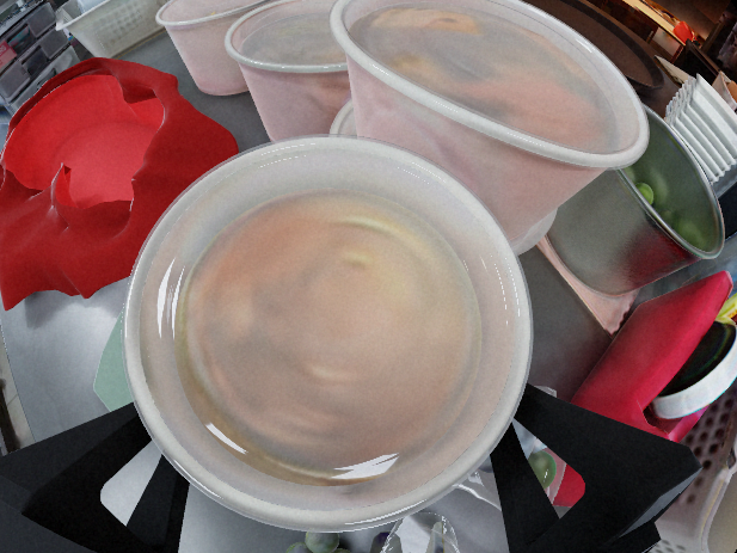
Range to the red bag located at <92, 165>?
Roughly 10.1 inches from the viewpoint.
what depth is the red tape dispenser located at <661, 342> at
6.5 inches.
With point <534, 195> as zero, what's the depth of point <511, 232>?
1.5 inches more distance.
